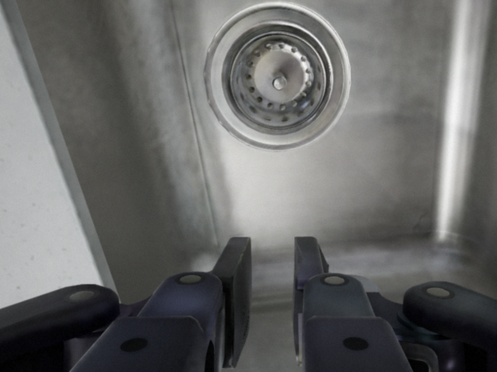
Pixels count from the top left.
For a straight-on approach to the point at (398, 47), shift the end effector 92 mm to the right and 112 mm up.
Lining my fingers up with the point at (393, 270) takes a sideways move of 106 mm to the right.
Looking down the gripper's axis, the fingertips are behind the point at (39, 241) by 79 mm.
The end-effector-frame vertical offset from the gripper line to the sink drain strainer comes out to 88 mm up.
The point at (393, 270) lies ahead of the gripper tips, along the gripper axis, by 250 mm.
In end-effector coordinates, the vertical delta from the gripper's pointing axis to the point at (393, 270) is 91 mm down.
